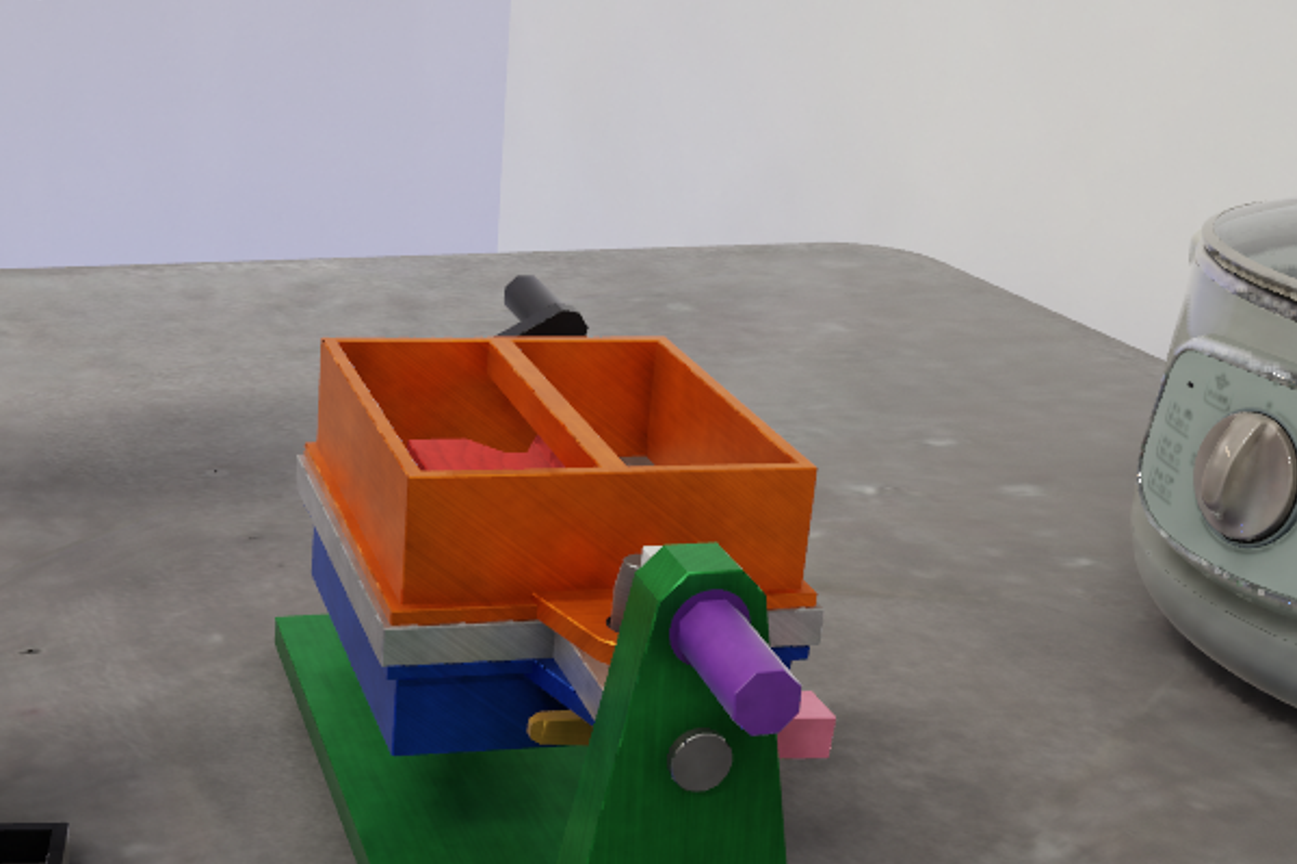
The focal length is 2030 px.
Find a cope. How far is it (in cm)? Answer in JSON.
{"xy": [367, 401], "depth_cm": 51.3}
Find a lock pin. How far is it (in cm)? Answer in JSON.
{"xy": [750, 670], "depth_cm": 39.1}
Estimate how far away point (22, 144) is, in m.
1.722
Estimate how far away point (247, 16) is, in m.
1.759
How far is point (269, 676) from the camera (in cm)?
64.4
